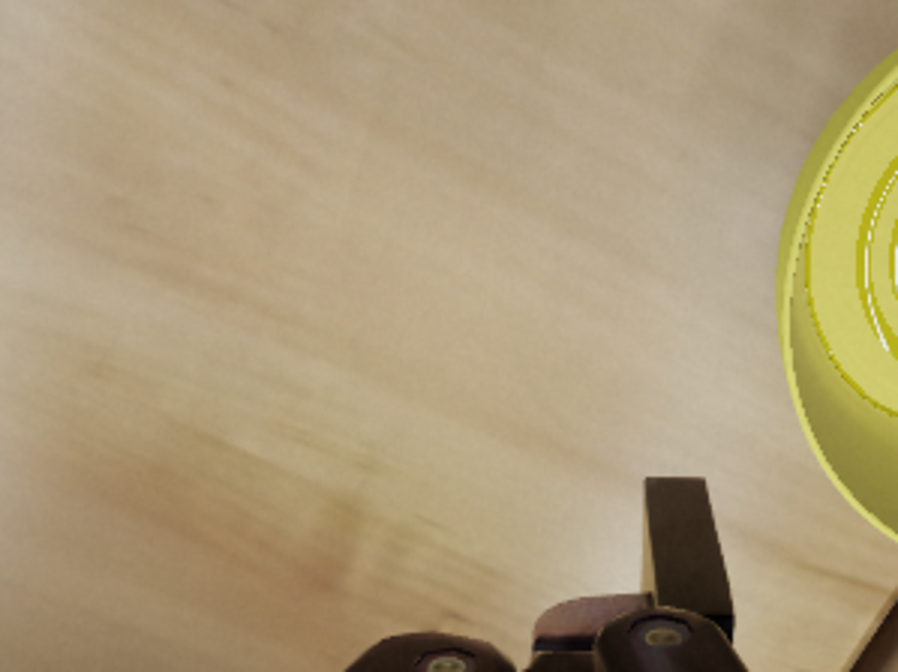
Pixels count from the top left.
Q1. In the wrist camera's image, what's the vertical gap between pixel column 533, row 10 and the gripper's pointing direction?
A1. Target offset 0.053m up.

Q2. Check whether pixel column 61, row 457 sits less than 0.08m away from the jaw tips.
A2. no

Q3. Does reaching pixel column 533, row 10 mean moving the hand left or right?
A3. Pixel column 533, row 10? left.

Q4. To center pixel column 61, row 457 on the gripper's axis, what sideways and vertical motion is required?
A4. You'd move 0.147m left and 0.037m down.

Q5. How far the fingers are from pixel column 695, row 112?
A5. Estimated at 0.151m.

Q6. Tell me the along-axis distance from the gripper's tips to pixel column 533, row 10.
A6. Around 0.142m to go.

